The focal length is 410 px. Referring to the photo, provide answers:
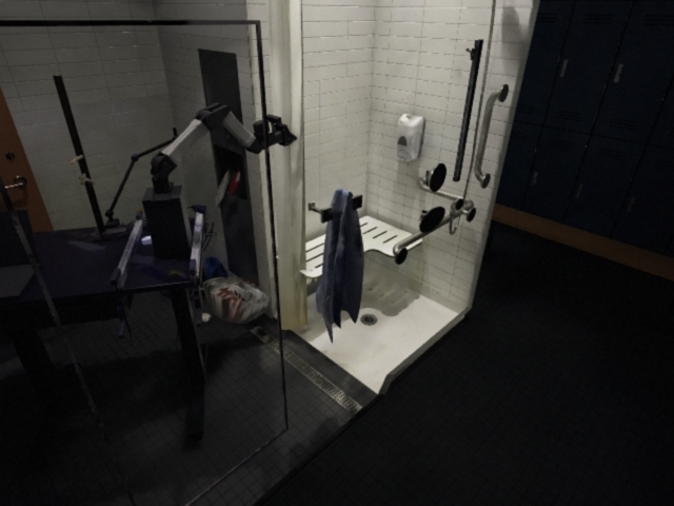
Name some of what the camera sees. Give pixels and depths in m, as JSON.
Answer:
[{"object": "white shower curtain", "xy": [289, 159], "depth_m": 2.124}, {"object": "blue grey towel", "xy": [343, 255], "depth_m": 1.726}, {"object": "white plastic bag", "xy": [224, 304], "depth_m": 2.682}]

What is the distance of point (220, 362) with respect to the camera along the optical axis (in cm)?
249.6

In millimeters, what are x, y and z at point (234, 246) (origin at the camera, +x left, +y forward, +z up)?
(707, 2848, 47)

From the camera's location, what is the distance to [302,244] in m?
2.41

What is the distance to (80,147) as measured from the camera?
5.447 feet

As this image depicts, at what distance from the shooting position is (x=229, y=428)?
82.76 inches

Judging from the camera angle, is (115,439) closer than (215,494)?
No

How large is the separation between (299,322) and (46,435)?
54.62 inches

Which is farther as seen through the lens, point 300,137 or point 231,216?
point 231,216

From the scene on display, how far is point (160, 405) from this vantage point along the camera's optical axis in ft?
7.28

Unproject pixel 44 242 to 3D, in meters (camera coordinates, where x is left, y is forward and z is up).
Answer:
(1.286, 1.821, 0.044)

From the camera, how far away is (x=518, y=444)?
2.05 meters

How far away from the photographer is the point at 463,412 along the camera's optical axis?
2.20m

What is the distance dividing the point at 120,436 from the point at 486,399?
6.277 feet

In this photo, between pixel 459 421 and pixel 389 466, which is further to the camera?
pixel 459 421

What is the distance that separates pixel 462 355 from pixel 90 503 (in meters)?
2.05

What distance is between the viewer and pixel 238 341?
8.717ft

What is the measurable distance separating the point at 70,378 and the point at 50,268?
36.15 inches
